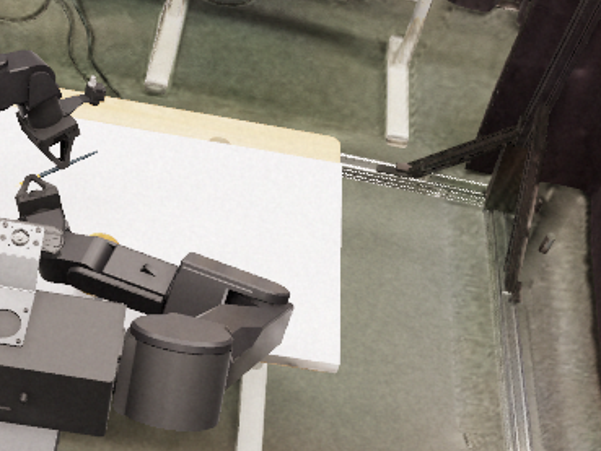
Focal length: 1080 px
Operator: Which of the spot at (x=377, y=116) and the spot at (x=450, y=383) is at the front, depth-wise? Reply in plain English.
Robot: The spot at (x=450, y=383) sits closer.
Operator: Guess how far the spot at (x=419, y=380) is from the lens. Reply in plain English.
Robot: The spot at (x=419, y=380) sits about 8.9 ft away.
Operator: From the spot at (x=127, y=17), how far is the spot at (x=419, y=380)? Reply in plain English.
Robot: Around 5.0 ft.
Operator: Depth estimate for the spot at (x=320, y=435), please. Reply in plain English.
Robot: I'd estimate 8.4 ft.
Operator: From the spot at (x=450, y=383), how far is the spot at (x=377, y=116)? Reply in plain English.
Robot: Just about 3.2 ft.
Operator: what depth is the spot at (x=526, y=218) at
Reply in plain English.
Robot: It's roughly 9.5 ft from the lens.
